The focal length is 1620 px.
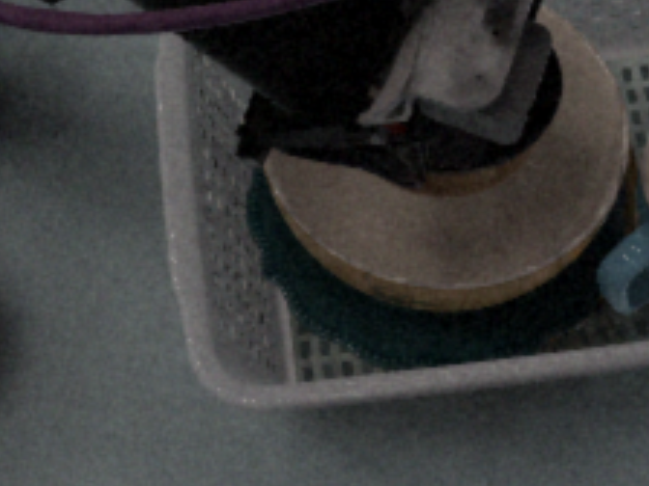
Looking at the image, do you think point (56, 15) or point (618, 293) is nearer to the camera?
point (56, 15)

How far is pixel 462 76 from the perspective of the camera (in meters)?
0.594

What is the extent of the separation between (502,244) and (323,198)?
0.326 ft

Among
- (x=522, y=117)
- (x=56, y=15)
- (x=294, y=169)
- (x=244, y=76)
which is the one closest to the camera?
(x=56, y=15)

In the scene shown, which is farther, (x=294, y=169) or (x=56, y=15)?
(x=294, y=169)

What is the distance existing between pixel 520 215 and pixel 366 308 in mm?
98

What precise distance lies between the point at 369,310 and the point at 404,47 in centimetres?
25.5

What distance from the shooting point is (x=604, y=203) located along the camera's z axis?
0.812 m

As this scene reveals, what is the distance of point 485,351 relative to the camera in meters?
0.834

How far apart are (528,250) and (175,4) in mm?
301

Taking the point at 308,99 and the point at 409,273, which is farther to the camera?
the point at 409,273

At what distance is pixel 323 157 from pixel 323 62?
0.095 meters

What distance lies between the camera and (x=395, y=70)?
0.626 metres

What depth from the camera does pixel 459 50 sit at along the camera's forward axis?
1.961 feet

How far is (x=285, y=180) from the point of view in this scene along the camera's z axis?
84.4 cm

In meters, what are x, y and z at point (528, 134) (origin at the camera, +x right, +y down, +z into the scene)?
(0.102, -0.054, 0.806)

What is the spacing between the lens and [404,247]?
2.850 feet

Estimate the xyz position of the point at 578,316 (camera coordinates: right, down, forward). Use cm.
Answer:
(13.3, 3.9, 84.4)

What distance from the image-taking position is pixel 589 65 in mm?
844

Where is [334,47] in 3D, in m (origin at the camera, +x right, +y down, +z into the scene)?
(0.004, -0.077, 0.646)

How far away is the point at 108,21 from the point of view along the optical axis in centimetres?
48.2

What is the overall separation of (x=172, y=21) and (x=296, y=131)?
188 mm

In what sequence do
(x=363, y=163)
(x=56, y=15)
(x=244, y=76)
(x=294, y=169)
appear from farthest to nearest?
(x=294, y=169), (x=363, y=163), (x=244, y=76), (x=56, y=15)
